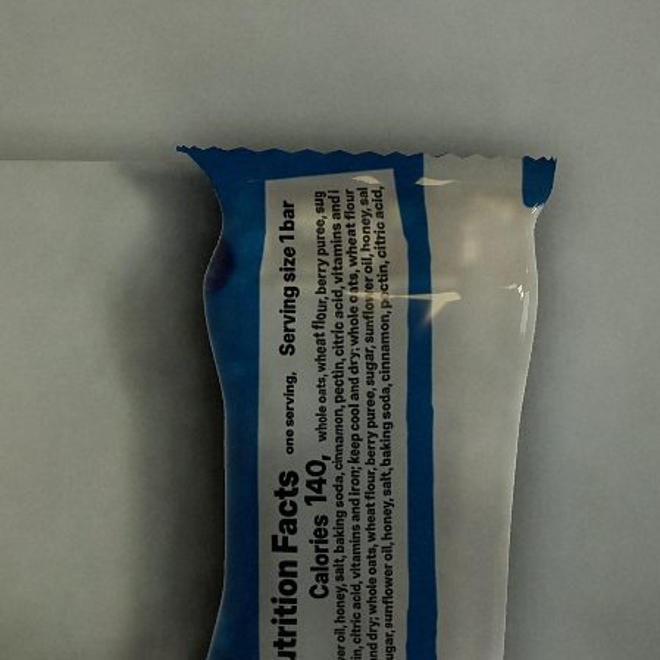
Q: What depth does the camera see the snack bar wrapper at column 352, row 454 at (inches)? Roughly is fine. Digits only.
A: 5
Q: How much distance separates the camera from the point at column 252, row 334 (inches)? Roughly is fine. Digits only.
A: 5
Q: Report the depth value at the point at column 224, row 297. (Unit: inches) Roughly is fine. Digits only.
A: 5
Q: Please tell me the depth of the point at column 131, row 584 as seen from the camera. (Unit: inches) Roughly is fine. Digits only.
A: 6
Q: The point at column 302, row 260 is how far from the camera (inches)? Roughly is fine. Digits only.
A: 5
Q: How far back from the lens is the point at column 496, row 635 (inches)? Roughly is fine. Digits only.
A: 5
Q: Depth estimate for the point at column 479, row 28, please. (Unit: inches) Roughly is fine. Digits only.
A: 5
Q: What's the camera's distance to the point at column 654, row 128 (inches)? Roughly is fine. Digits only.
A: 6
